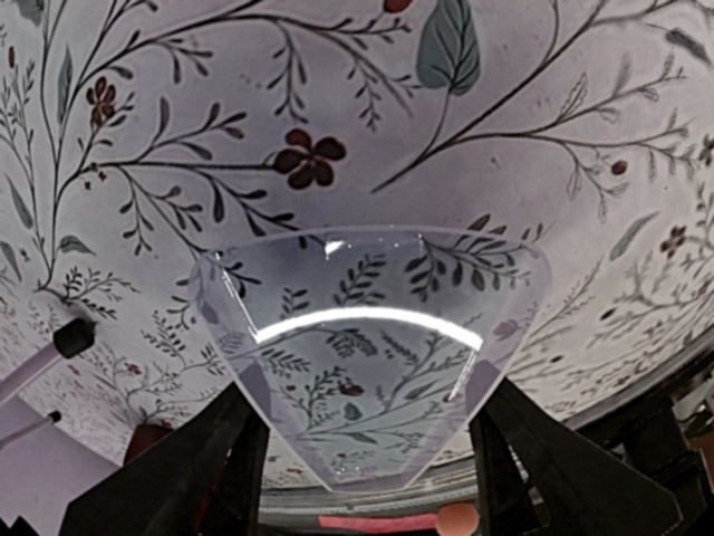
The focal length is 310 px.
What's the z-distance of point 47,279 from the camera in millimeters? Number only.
114
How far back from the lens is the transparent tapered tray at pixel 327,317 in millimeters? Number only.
80
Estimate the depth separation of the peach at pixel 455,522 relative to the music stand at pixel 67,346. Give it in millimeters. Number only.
218
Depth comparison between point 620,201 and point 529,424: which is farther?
point 620,201
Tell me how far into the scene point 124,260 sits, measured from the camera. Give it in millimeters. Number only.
104
